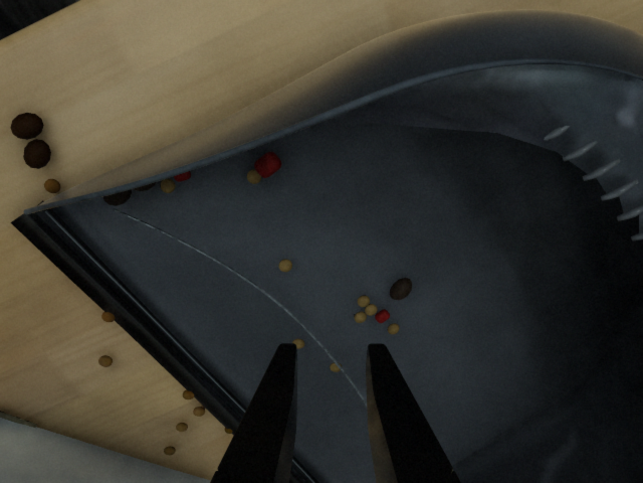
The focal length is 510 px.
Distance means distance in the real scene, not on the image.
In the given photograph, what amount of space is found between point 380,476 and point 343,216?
102 mm

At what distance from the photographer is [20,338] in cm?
20.5

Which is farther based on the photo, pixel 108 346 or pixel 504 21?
pixel 108 346

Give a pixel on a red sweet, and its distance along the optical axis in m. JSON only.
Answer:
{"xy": [274, 162], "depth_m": 0.176}

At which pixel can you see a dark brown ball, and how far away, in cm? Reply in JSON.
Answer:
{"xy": [41, 149], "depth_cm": 17.0}

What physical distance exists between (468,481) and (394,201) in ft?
0.524

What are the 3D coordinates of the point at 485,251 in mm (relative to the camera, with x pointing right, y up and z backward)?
(67, -4, -210)

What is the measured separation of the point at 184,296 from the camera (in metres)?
0.201

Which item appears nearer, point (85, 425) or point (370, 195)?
point (370, 195)

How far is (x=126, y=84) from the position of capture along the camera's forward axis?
169 millimetres

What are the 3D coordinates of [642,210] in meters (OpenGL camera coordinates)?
(0.079, 0.008, -0.126)

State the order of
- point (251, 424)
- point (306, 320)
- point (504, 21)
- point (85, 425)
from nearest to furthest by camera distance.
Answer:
point (251, 424) < point (504, 21) < point (306, 320) < point (85, 425)

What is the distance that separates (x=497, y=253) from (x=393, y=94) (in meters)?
0.113

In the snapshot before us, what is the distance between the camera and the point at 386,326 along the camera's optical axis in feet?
0.705

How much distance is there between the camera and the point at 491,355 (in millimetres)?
235

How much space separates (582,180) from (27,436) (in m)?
0.254

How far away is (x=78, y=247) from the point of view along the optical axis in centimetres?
18.6

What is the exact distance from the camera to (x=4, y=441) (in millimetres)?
211

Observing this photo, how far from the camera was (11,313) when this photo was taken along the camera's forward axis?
20.0cm
